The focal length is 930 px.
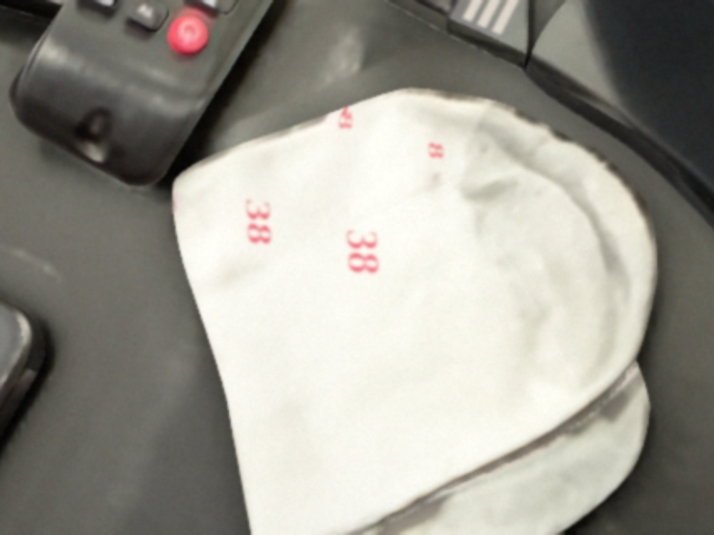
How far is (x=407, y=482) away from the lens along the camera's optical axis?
0.231m

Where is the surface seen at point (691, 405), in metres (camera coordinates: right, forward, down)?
(0.089, 0.248, 0.037)

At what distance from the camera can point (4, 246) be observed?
0.265 meters

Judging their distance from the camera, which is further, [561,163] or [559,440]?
[561,163]

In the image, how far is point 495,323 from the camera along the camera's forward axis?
23.2 cm

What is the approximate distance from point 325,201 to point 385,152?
0.022 metres

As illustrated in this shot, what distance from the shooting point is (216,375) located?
0.254 metres

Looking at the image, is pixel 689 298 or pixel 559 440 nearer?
pixel 559 440

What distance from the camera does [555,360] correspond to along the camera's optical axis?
22.8 centimetres

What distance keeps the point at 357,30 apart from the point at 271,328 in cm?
9.7

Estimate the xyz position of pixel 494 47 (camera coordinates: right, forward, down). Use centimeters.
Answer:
(4.0, 27.2, -6.4)

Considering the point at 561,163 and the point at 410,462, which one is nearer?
the point at 410,462

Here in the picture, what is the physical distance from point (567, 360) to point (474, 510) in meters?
0.044

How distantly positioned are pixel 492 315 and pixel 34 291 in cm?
12.7

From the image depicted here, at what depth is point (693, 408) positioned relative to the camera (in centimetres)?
24.7

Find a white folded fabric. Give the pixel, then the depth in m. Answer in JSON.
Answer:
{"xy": [515, 291], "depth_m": 0.234}

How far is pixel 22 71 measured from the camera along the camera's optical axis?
25.0cm

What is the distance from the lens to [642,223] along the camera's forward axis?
24.6cm
